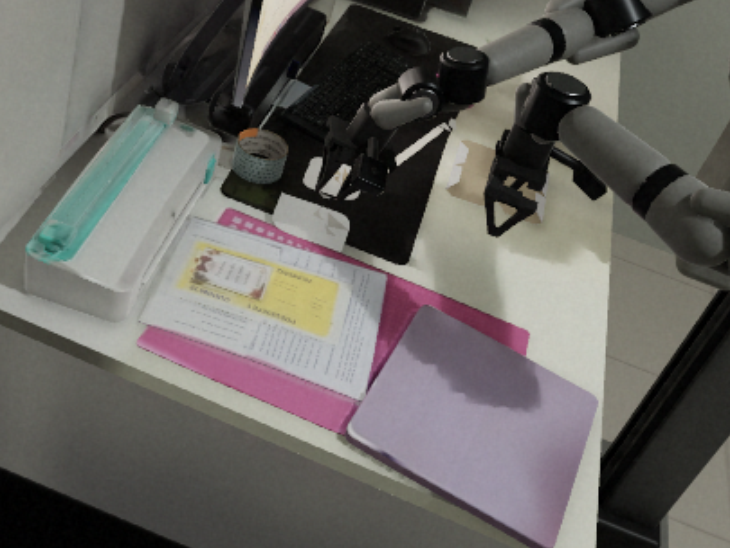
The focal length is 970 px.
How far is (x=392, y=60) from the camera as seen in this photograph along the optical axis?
1.761m

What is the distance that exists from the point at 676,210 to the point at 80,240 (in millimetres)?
654

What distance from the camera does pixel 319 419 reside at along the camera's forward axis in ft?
3.612

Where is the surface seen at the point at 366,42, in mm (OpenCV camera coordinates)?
(3, -429, 1774)

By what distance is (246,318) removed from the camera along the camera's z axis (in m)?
1.180

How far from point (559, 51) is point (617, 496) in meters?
0.820

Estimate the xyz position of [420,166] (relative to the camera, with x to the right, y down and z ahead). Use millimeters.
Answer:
(89, -172, 1548)

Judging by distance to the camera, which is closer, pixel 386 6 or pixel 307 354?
pixel 307 354

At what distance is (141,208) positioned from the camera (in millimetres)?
1196

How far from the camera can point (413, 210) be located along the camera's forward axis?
145.4 cm

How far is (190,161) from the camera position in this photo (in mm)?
1302

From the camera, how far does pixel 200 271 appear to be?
1.213 metres

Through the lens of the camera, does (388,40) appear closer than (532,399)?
No

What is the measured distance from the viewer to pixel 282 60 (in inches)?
61.09

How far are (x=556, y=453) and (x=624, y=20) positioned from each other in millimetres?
611

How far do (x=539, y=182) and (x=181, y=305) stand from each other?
18.29 inches

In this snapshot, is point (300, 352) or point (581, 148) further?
point (300, 352)
